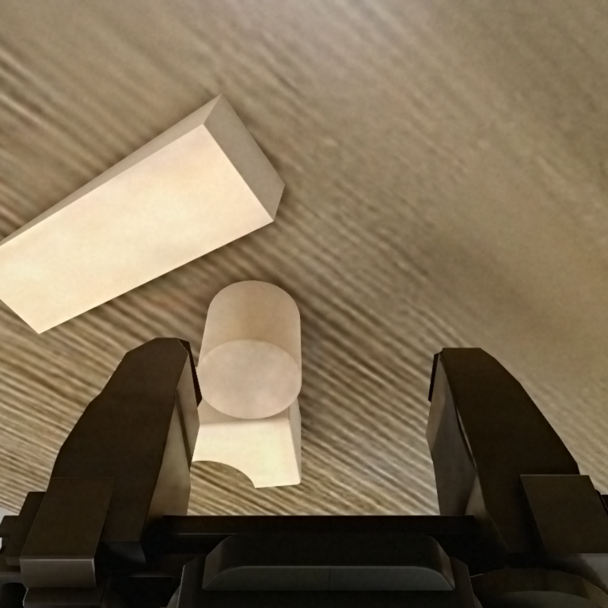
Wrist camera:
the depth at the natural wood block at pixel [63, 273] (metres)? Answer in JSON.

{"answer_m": 0.172}

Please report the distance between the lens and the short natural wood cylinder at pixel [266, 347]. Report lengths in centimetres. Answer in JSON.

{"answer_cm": 16.0}

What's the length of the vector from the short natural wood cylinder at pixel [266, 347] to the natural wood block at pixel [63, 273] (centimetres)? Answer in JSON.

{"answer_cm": 6.3}

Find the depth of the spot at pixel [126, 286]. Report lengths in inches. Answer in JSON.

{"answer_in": 6.8}

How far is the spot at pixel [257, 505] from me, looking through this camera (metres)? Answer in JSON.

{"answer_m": 0.244}

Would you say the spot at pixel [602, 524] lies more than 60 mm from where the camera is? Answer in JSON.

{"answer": true}

